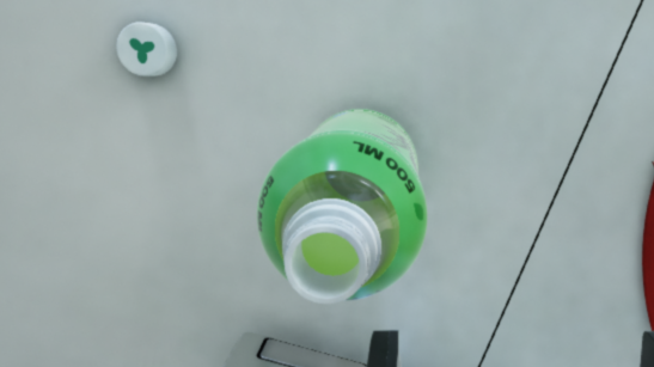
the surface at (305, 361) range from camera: 14.1 inches
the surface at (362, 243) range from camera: 7.4 inches
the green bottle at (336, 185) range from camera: 8.5 inches
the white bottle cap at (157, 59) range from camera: 14.6 inches
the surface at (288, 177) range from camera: 9.0 inches
